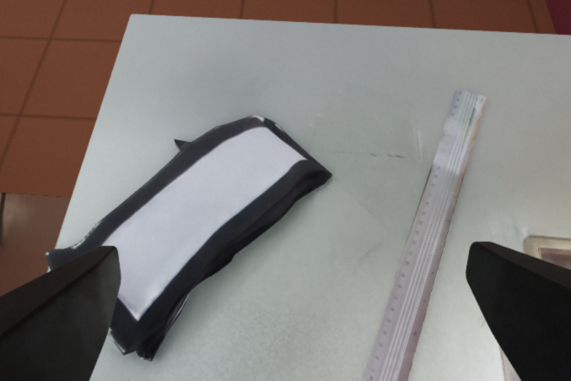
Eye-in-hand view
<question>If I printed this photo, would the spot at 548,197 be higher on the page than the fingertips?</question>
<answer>Yes.</answer>
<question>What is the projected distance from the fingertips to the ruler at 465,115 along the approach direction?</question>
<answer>Estimated 34.2 centimetres.</answer>
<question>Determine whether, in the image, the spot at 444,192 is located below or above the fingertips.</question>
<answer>In the image, the spot at 444,192 is above the fingertips.</answer>
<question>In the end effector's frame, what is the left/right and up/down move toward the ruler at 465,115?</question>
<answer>It's 20.5 centimetres to the right and 3.2 centimetres down.</answer>
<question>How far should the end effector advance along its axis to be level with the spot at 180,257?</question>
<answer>20.2 centimetres ahead.</answer>
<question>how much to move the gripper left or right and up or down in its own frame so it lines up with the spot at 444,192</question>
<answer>To center the spot at 444,192 on the tool axis, the gripper moves 16.8 centimetres to the right and 8.9 centimetres down.</answer>
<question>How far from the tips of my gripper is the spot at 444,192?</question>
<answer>Estimated at 33.9 centimetres.</answer>
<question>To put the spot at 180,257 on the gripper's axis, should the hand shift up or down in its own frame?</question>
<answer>In the tool frame, the vertical direction toward the spot at 180,257 is down.</answer>
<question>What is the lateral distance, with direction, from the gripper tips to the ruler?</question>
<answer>Roughly 20.5 centimetres to the right for the ruler.</answer>
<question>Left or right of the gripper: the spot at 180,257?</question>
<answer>Left, I think.</answer>
